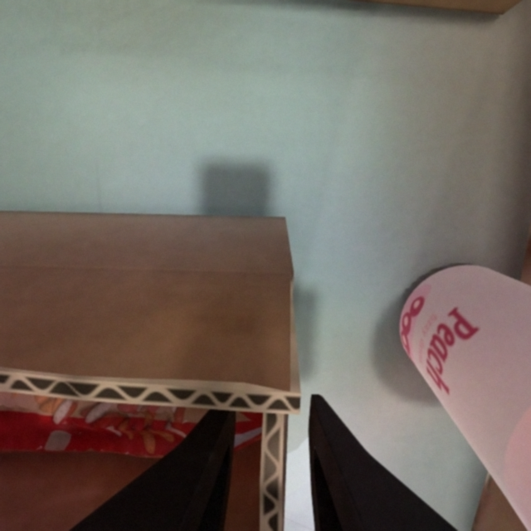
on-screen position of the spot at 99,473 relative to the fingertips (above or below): below
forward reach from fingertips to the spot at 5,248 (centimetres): 2.9
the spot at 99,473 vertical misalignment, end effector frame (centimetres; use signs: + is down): 6.5
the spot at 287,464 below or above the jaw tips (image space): below
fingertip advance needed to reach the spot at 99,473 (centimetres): 2.8
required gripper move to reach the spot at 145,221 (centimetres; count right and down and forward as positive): (-7.4, -2.9, 11.1)
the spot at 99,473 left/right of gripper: left
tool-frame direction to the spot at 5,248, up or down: up
